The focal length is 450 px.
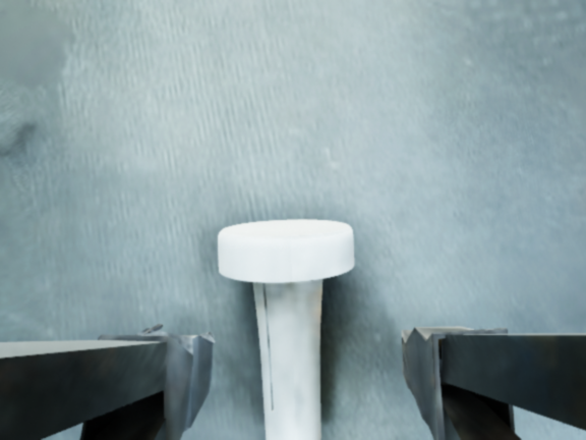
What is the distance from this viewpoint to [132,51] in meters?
0.13

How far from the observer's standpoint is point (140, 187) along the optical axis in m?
0.13

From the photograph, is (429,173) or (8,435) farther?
(429,173)

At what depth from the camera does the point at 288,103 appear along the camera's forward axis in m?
0.13

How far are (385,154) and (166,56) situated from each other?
0.230 feet

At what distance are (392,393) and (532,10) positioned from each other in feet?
0.39

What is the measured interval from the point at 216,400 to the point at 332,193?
66 mm

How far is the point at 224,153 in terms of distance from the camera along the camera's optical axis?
0.426 feet

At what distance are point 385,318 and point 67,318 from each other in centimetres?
8.8

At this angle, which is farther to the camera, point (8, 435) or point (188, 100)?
point (188, 100)

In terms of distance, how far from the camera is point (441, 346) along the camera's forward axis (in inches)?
3.56

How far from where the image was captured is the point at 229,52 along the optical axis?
0.13 metres

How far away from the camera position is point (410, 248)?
0.407 feet

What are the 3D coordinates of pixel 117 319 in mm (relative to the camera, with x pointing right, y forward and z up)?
(-49, 127, -28)

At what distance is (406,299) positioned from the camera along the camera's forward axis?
12.3cm

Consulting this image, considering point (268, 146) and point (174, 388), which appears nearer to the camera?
point (174, 388)

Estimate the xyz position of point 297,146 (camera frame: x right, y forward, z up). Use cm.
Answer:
(0.1, 12.9, 2.1)
